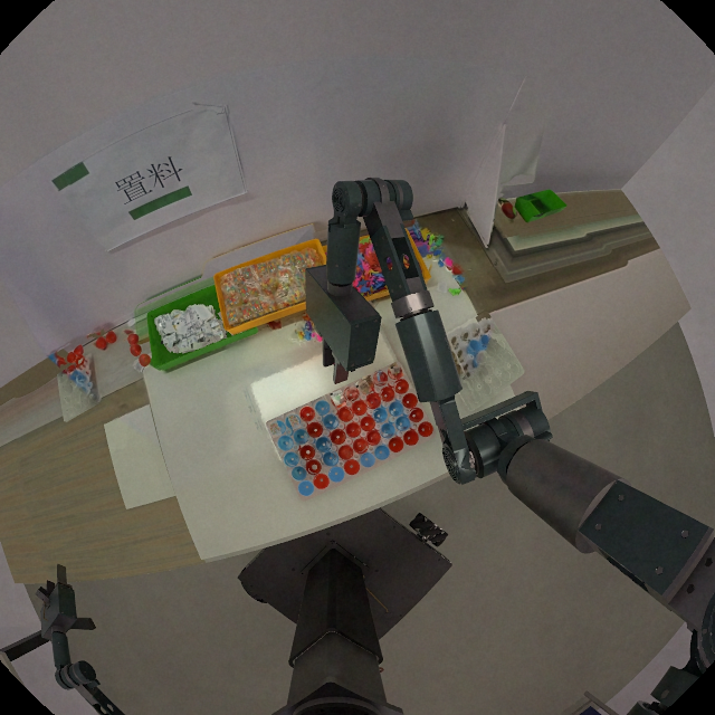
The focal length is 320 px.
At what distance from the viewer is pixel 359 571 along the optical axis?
0.892 metres

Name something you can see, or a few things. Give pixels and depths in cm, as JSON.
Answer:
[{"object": "plastic capsule holder", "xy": [333, 485], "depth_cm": 57.8}, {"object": "white sheet", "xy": [148, 479], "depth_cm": 56.7}, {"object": "white plastic rack", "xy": [472, 354], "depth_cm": 66.8}, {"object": "green tray", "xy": [163, 358], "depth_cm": 63.4}, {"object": "partition board", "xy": [479, 197], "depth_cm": 73.2}]

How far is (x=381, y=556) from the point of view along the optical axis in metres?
0.968

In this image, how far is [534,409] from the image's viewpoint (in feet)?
1.186

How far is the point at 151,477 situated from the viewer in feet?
1.869

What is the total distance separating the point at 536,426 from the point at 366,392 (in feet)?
1.104

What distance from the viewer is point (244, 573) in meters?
0.914

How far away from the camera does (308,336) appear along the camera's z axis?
0.673 metres

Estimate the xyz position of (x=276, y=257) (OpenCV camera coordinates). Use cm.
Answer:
(-17.6, -21.7, 66.3)

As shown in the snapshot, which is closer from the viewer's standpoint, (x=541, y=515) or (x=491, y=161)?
(x=541, y=515)

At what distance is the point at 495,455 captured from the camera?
33.7cm

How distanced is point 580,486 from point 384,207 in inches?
13.48

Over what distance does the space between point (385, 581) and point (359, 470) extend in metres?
0.676

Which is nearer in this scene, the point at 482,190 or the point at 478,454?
the point at 478,454

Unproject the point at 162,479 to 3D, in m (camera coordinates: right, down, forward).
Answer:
(-0.418, 0.262, 0.571)

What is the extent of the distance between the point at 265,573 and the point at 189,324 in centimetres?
87.5

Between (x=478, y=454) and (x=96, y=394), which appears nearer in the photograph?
(x=478, y=454)

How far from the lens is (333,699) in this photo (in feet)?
0.871
